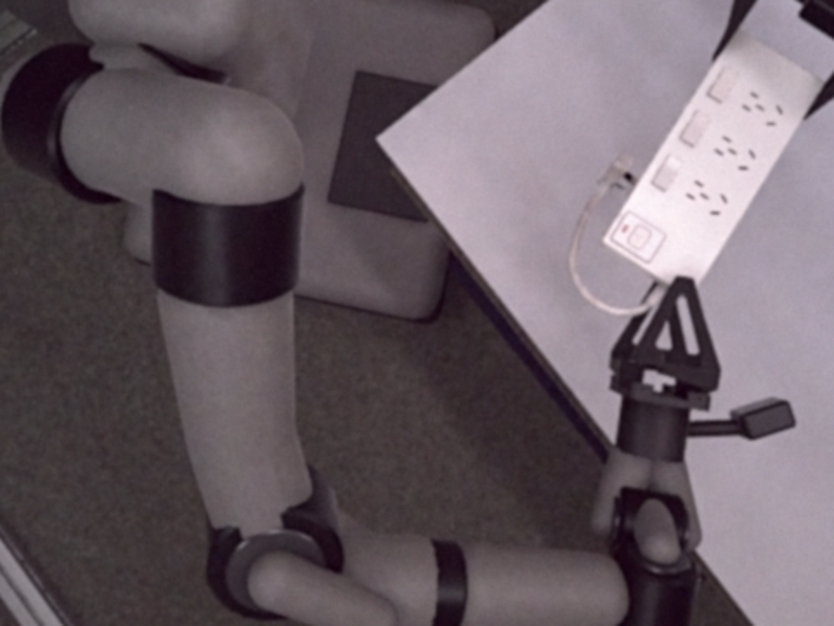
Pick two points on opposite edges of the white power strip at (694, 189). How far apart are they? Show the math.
Actual size ≈ 21.7 cm
Edge pixels: (643, 272), (779, 53)
Apparent size = √((779 - 643)² + (272 - 53)²) = 258 px
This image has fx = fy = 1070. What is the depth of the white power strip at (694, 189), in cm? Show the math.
Distance from the camera = focal length × actual size / apparent size = 1070 × 21.7 / 258 = 90.0 cm
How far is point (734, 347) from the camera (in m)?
1.103
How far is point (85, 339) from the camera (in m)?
1.718
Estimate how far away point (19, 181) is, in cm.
175.1
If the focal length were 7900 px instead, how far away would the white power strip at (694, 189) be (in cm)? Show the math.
Distance from the camera = focal length × actual size / apparent size = 7900 × 21.7 / 258 = 664.5 cm
